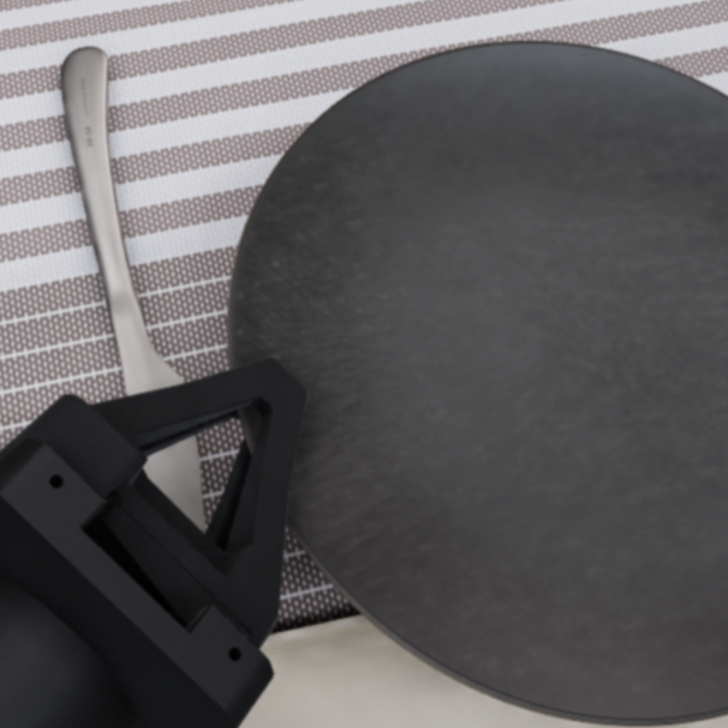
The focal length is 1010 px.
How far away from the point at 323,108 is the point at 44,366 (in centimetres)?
14.4

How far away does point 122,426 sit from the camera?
0.729 ft

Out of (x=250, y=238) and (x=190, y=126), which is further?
(x=190, y=126)

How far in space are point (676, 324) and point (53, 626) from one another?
0.212m

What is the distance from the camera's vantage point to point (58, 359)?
0.346 m

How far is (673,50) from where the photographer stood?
1.347 feet

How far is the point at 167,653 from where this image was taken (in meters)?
0.175

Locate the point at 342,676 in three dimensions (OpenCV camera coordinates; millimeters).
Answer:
(-7, 97, 313)

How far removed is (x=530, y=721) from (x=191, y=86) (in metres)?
0.258

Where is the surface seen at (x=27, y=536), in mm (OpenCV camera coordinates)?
(-59, 30, 175)

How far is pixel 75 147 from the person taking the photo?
1.208ft

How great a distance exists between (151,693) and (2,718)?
27 mm

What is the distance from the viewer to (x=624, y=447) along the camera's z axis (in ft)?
0.984

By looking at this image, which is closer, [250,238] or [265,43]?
[250,238]

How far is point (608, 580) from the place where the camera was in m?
0.279

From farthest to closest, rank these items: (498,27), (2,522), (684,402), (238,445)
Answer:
(498,27) > (238,445) > (684,402) > (2,522)

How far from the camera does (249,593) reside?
0.716 feet
